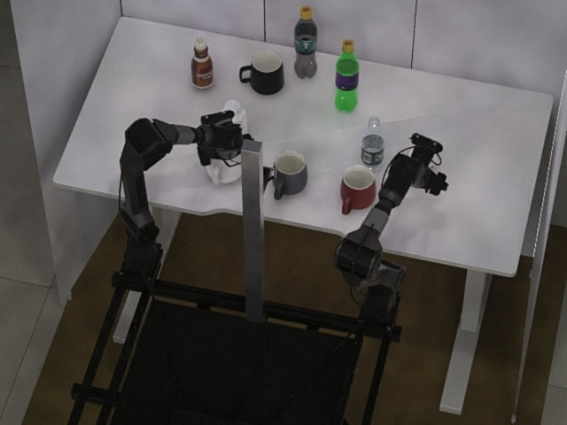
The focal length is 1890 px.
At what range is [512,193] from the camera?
4800 millimetres

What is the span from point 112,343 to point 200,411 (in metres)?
1.002

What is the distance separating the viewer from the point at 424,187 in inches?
173.04

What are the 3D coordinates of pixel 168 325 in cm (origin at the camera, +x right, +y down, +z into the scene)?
(-28.1, 27.7, 462.5)

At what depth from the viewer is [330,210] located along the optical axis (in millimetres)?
4769

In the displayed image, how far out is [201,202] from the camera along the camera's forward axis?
4785 millimetres

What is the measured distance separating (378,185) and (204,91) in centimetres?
55.5

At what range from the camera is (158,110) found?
195.78 inches

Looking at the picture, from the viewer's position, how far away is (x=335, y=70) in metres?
5.057

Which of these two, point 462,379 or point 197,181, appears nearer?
point 197,181

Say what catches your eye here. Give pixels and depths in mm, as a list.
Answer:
- black mug (264,63): 5029 mm
- green soda bottle (348,80): 4848 mm
- red mug (361,194): 4710 mm
- water bottle (376,137): 4743 mm
- dark gray mug (295,179): 4742 mm
- brown coffee bottle (202,60): 4931 mm

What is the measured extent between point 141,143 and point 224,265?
1.267m

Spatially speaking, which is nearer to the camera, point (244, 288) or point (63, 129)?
point (63, 129)

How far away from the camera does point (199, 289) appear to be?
4696mm

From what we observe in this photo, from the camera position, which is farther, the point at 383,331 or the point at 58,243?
the point at 58,243

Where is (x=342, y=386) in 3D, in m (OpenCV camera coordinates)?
(0.140, 0.415, 4.499)

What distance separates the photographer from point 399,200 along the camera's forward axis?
4282mm

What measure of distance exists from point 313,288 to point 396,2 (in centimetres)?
103.4
